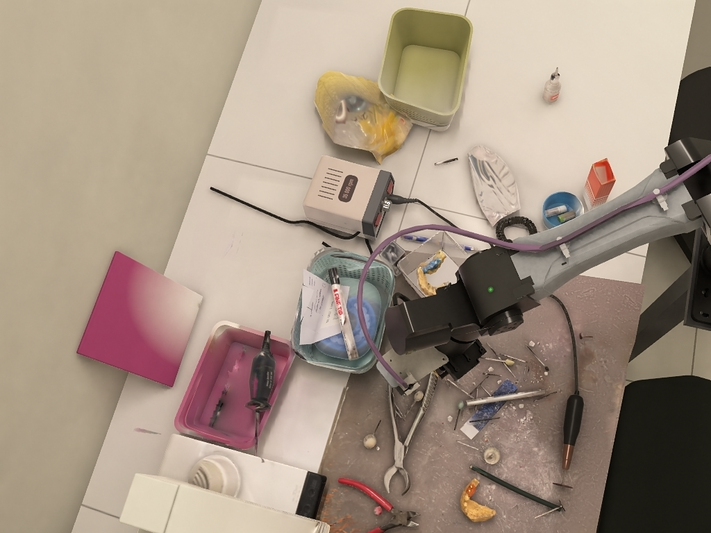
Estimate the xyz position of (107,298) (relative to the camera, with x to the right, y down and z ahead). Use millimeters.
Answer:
(-347, 44, 971)

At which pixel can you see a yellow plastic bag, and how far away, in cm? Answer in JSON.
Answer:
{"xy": [357, 100], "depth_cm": 114.2}

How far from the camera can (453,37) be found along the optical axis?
120.3 cm

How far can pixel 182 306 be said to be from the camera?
108.8 cm

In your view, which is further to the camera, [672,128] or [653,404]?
[672,128]

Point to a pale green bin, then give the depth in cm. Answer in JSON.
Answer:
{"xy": [432, 66], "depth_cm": 122.3}

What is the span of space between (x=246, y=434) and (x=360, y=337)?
0.226 meters

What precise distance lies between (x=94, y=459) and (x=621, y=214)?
2.707ft

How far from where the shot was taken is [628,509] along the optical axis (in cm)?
115.7

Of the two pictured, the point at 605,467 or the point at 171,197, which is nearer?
the point at 605,467

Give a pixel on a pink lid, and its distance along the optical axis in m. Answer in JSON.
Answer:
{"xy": [159, 308], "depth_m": 1.049}

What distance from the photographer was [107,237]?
37.61 inches

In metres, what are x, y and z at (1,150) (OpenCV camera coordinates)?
(-0.369, -0.120, 0.723)

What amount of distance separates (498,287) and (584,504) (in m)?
0.422

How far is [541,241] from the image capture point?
0.718m

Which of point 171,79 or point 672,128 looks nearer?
point 171,79

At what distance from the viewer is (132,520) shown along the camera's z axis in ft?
2.771

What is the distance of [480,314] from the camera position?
2.436 ft

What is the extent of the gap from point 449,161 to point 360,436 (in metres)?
0.471

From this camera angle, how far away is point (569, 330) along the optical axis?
3.431ft
